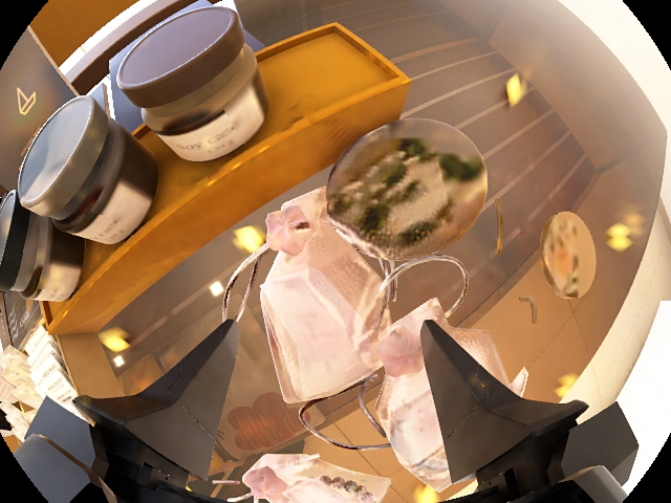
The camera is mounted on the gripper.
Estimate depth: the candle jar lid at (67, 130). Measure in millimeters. It's 62 millimeters away.
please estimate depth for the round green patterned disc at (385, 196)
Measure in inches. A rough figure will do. 6 inches.
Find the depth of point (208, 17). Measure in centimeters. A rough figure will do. Its depth is about 7 centimeters.
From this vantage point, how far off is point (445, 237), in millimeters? 145 millimeters or so.
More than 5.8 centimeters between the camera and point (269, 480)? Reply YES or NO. YES
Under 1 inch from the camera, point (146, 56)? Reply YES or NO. NO
